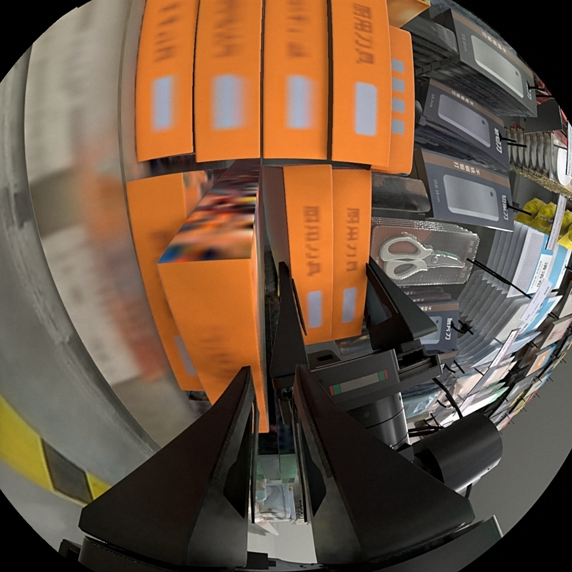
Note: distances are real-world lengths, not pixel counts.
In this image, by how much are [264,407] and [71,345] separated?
0.621 feet

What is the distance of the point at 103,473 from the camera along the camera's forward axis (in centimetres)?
14.5

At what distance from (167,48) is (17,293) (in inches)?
7.22

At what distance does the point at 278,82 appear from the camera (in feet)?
0.262

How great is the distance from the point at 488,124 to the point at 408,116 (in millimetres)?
336

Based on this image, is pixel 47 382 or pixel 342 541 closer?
pixel 342 541

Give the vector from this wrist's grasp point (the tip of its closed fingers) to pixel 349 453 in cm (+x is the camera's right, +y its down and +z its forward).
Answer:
(1.9, -0.3, -5.4)

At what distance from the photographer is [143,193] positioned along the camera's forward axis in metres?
0.086

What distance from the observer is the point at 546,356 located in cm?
57.2

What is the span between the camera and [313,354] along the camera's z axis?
0.236 m

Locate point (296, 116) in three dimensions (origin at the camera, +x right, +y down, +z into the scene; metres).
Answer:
(0.004, -0.075, 0.089)

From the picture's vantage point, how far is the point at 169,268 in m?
0.064

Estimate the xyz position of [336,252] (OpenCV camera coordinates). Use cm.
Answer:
(3.3, -2.2, 15.5)

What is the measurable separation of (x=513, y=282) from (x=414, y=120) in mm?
392

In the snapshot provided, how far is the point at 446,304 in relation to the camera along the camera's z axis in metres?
0.421

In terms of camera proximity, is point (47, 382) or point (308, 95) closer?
point (308, 95)

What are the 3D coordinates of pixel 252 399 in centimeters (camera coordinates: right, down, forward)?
(-1.2, 4.1, 7.9)

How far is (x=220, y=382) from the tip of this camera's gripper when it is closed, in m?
0.025

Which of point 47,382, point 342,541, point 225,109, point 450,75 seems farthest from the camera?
point 450,75

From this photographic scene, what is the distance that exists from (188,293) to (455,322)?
1.769 feet

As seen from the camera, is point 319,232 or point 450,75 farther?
point 450,75

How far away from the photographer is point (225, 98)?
80 mm

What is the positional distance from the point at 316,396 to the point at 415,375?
3.35 inches

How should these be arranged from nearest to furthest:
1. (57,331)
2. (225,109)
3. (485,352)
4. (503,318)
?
(225,109) → (57,331) → (503,318) → (485,352)

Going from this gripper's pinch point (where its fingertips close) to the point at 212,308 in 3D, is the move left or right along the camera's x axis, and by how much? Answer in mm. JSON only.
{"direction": "left", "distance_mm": 17}

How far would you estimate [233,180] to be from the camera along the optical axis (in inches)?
5.73

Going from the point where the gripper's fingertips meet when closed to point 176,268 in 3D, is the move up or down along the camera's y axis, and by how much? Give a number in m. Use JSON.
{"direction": "up", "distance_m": 0.043}
